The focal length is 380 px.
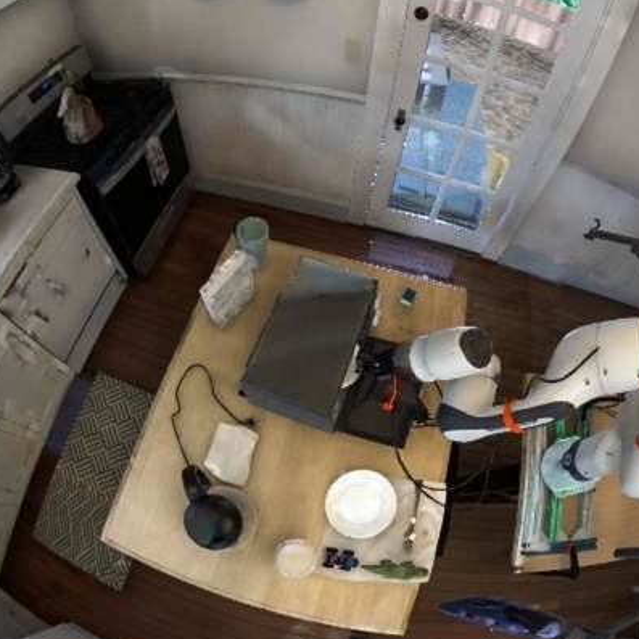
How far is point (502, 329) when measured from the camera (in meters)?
2.140

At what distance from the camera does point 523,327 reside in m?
2.152

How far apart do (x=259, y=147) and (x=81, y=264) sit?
121.9 centimetres

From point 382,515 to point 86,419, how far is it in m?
1.645

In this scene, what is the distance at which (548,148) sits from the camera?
1.530 m

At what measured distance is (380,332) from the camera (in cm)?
107.4

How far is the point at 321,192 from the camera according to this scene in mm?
2274

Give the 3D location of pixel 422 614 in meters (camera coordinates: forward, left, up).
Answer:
(1.408, -0.507, -1.433)

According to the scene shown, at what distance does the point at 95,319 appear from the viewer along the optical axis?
6.006ft

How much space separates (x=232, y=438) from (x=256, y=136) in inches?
68.66

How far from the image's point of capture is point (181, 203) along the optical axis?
2.267 metres

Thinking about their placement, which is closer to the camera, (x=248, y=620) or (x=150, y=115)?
(x=248, y=620)

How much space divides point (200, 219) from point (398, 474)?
207.5 cm

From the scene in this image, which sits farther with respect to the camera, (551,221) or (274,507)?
(551,221)

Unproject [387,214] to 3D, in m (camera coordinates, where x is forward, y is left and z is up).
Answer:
(2.312, -0.434, 0.657)

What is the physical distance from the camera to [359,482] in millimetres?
874
